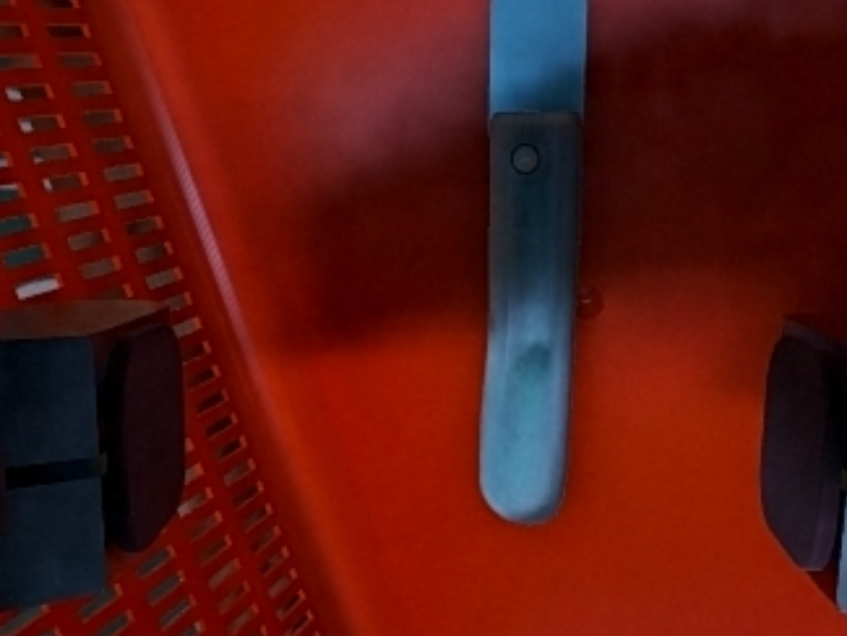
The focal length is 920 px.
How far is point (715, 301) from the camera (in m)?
0.21
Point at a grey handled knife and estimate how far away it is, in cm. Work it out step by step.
Position in the image: (519, 207)
Edge pixels: (490, 156), (580, 159)
Apparent size = sqrt((580 - 490)^2 + (159 - 156)^2) = 90 px
Real size ≈ 2.0 cm
Distance from the camera = focal length * real size / apparent size = 920 * 2.0 / 90 = 20.4 cm
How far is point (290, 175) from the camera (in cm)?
22.8
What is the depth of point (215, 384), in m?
0.24
